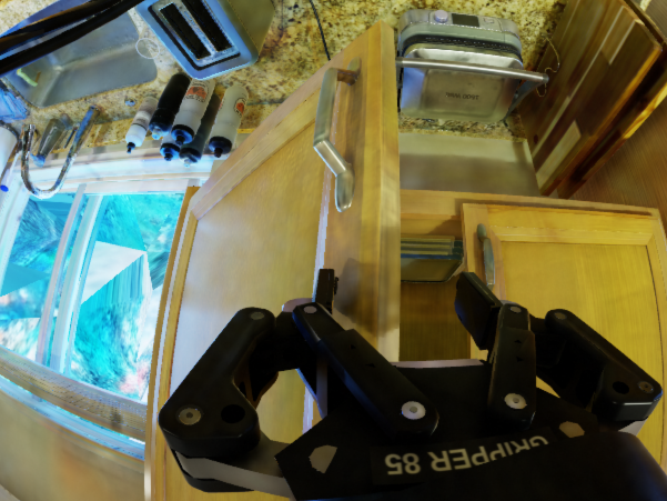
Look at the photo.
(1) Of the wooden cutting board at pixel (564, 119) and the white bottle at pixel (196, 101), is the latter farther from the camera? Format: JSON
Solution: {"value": true}
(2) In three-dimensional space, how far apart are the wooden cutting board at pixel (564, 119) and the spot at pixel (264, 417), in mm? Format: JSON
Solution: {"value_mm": 803}
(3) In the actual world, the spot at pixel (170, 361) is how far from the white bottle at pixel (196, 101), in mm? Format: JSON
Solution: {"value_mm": 705}
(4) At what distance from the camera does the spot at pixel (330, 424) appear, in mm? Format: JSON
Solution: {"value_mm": 74}
